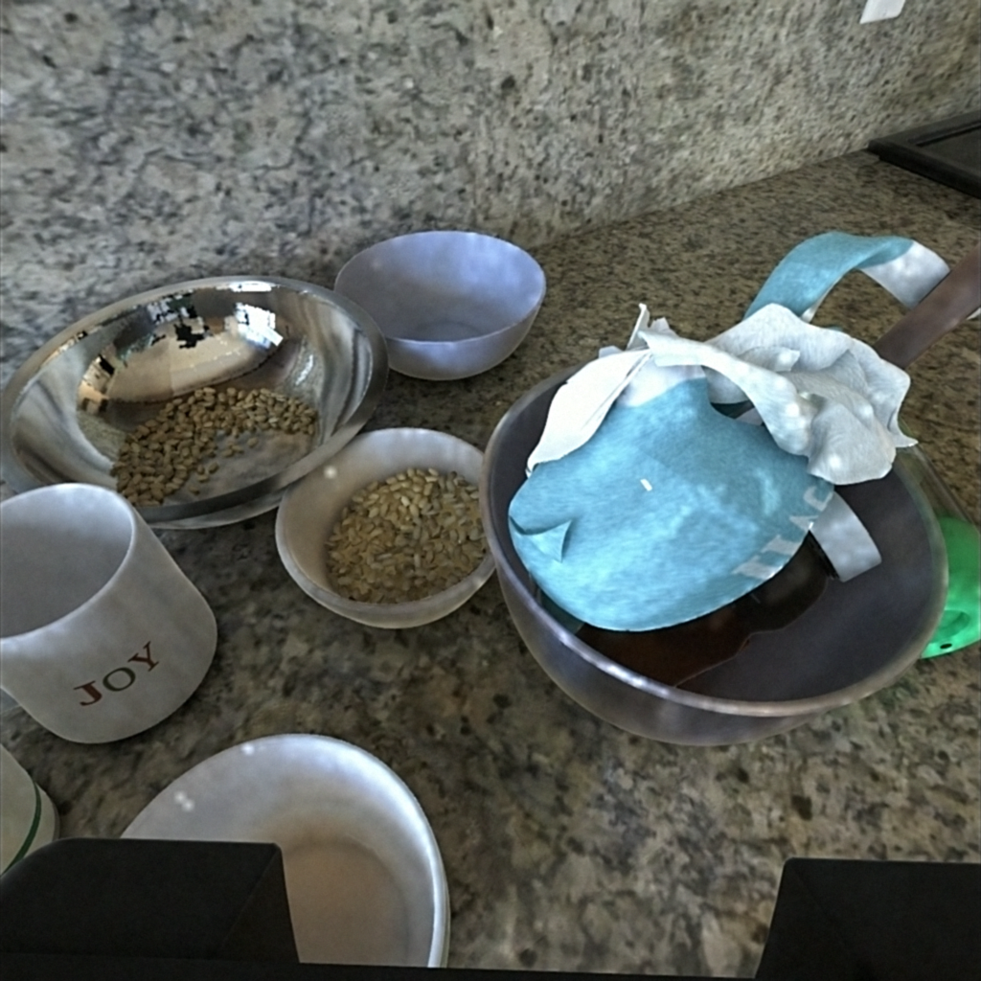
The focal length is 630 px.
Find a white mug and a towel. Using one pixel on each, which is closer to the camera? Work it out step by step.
White mug: at (117, 619), depth ≈ 27.5 cm
Towel: at (751, 443), depth ≈ 22.5 cm
Depths: 22.5 < 27.5
Closer: towel
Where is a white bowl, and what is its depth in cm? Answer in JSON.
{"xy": [416, 279], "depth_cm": 57.1}
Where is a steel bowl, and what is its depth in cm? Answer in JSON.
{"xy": [221, 327], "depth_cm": 49.8}
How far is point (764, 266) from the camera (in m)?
0.645
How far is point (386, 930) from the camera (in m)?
0.267
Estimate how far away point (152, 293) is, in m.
0.472
